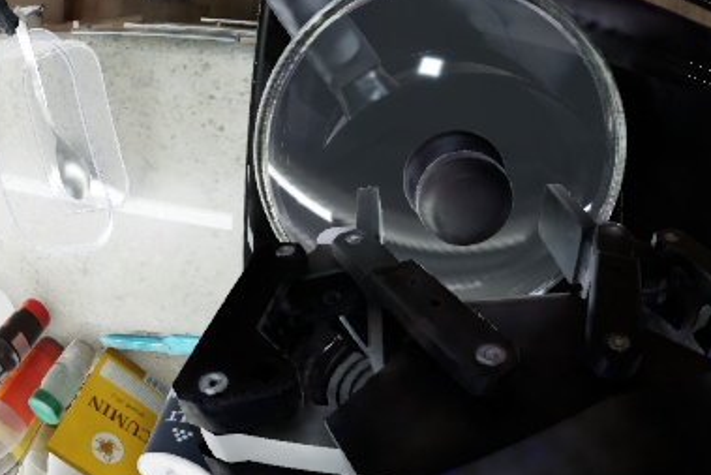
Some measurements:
How far forward along the approach axis does the metal spoon at <70, 162> sit relative to the gripper's fingertips? Roughly is fine. approx. 19 centimetres
How far forward along the approach axis does the spot at pixel <306, 27> sit relative to the gripper's fingertips? Roughly is fine. approx. 5 centimetres
How far forward along the approach axis does the spot at pixel <698, 181> sit relative to the gripper's fingertips? Roughly is fine. approx. 15 centimetres
Is the metal spoon at <70, 162> leftward or rightward of the gripper? left
how far is the spot at pixel <306, 27> off the gripper centerline, left or right? Roughly is fine. 6 centimetres to the left
Sideways adjustment for the spot at pixel <698, 181>? Roughly is fine. 26 centimetres to the right
How much higher or lower than the tool line is the spot at pixel <306, 27>, as seen by the wrist camera? Roughly is fine. 7 centimetres up
